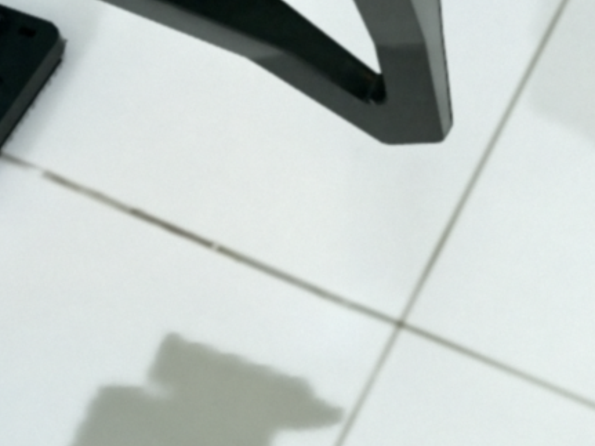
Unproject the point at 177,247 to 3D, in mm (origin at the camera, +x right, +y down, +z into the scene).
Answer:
(-53, 11, 561)

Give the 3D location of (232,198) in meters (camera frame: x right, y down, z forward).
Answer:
(-0.029, -0.011, 0.568)

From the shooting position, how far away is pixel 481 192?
0.548 meters

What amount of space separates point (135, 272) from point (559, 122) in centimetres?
20.2

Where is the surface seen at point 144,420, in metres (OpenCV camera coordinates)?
(-0.063, 0.081, 0.525)

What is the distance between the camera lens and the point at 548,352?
50.8cm

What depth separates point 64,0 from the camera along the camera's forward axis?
2.101ft

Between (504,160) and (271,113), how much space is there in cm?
11.3

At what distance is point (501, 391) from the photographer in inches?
19.84

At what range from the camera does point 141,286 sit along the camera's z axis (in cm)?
55.4

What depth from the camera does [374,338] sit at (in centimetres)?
52.4

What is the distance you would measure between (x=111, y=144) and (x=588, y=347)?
242mm

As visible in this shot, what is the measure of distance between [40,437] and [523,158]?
240 millimetres

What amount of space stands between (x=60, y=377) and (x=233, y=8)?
0.353 m

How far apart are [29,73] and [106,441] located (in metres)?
0.185

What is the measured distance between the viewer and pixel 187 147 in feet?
1.920

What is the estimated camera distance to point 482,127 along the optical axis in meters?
0.563

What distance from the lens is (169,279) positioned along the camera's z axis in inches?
21.80
